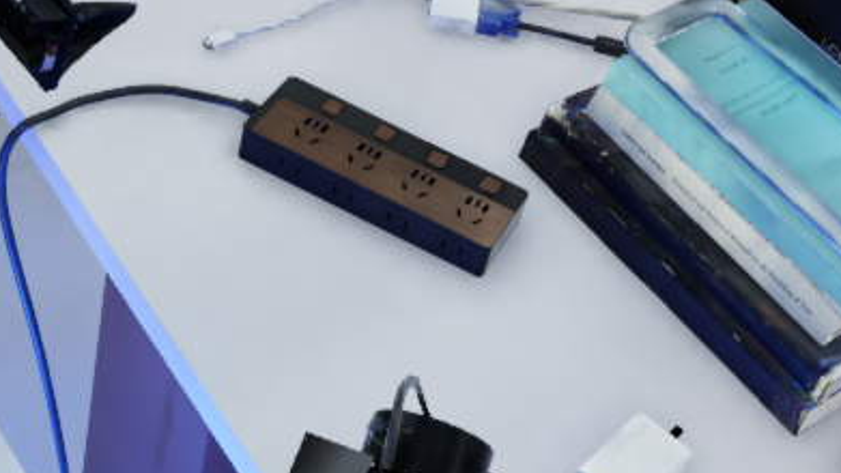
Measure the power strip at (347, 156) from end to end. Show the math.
Real span ≈ 21.3 cm
Opposite edges: (241, 103), (509, 237)
Span in the image = √((509 − 241)² + (237 − 103)²) = 300 px
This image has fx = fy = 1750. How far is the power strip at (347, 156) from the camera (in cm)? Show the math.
Depth = focal length × real span ÷ span in the image = 1750 × 21.3 ÷ 300 = 124.2 cm
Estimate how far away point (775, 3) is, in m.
1.19
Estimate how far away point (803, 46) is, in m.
1.31
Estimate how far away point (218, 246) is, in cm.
114.0
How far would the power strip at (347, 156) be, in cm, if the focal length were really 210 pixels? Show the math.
Depth = focal length × real span ÷ span in the image = 210 × 21.3 ÷ 300 = 14.9 cm
